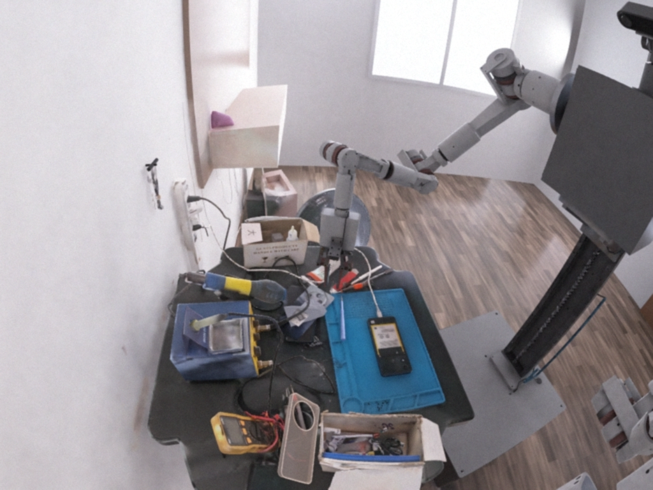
Measured in 3D, the distance from the open black phone at (381,337) to the clear phone case at (291,462) is 375 mm.
From the lens, the blue silicone mat at (359,381) is about 670 mm away.
The segment joining the spot at (133,31) and the blue silicone mat at (359,381) has a length of 920 mm.
The depth offset of the open black phone at (381,337) relative to the spot at (4,205) is 509 mm.
Of the clear phone case at (291,462) and the spot at (147,316), nearest the camera position is the clear phone case at (291,462).
The spot at (330,261) is more remote from the camera than the spot at (159,217) by 167 mm.
